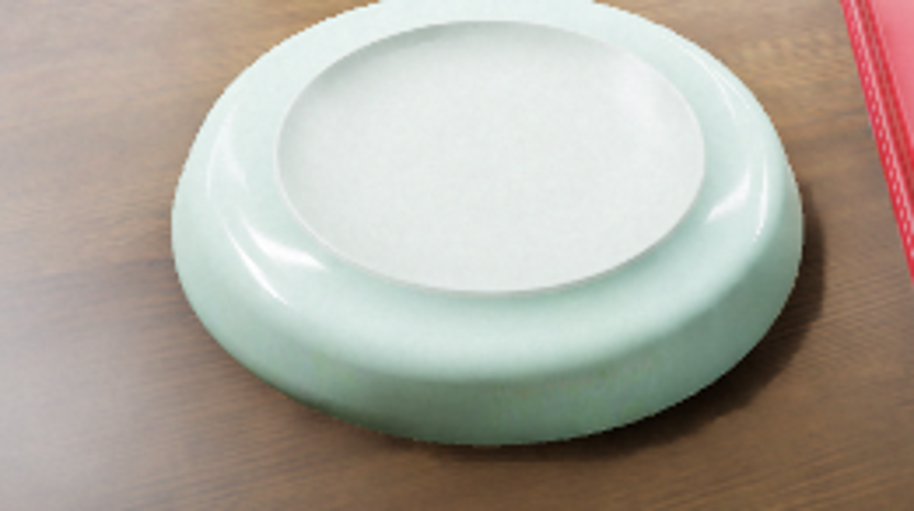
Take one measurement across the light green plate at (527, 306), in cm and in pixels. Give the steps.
True size ~ 17.3 cm
Edge pixels: (171, 217), (801, 217)
Apparent size = 801 - 171 = 630 px
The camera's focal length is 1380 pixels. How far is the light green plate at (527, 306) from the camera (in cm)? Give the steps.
Depth = focal length * true size / apparent size = 1380 * 17.3 / 630 = 37.9 cm
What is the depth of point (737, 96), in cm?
41.3
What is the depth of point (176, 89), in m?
0.44
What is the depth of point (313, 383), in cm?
34.8
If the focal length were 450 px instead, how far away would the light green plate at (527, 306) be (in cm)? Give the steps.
Depth = focal length * true size / apparent size = 450 * 17.3 / 630 = 12.4 cm
